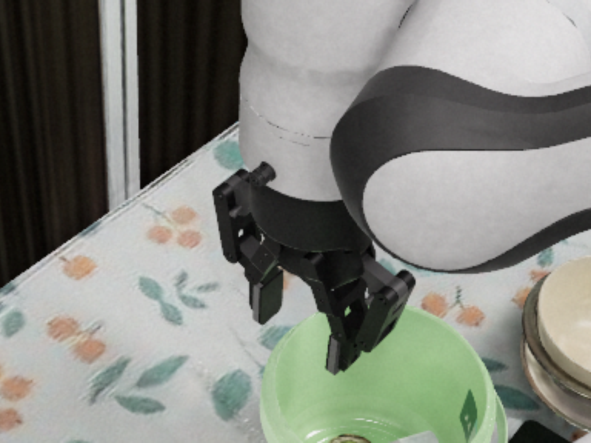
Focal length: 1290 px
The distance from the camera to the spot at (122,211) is 1043 millimeters.
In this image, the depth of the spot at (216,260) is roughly 1014 millimeters.
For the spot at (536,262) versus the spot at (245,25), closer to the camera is the spot at (245,25).
